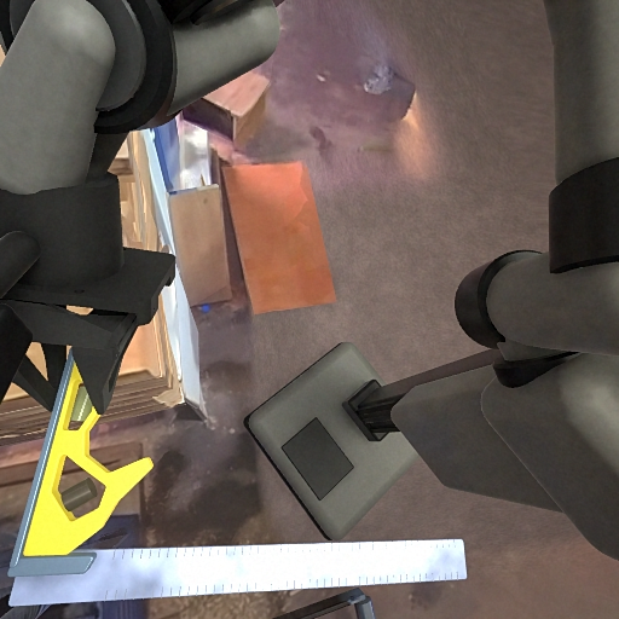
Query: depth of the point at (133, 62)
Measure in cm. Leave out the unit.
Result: 12.4
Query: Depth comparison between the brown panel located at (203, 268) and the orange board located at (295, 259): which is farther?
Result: orange board
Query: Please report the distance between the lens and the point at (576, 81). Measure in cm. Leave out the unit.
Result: 23.0
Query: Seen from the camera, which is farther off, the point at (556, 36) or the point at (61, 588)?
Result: point at (556, 36)
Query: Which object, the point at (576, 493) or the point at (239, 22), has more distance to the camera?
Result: point at (576, 493)
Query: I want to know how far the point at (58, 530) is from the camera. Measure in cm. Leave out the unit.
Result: 20.3
